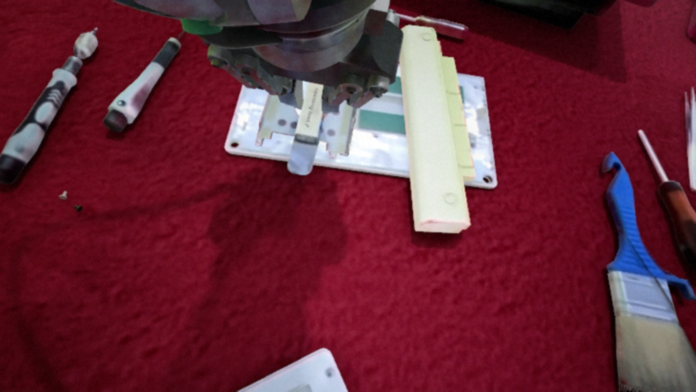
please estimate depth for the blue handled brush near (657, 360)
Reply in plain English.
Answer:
23.8 cm or so.
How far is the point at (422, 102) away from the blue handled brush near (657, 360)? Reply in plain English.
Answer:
They're about 23.8 cm apart.
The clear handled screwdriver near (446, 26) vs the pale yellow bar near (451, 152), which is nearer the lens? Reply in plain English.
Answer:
The pale yellow bar, it seems.
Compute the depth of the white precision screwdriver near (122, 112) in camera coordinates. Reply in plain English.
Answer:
The camera is 27.0 cm from the white precision screwdriver near (122, 112).
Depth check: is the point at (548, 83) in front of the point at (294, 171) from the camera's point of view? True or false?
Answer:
false
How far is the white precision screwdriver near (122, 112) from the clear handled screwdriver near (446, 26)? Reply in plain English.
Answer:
Estimated: 30.2 cm.
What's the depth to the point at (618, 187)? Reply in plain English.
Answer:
It's 30.4 cm away.
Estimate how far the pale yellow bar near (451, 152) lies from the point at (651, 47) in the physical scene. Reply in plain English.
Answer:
They're about 32.8 cm apart.
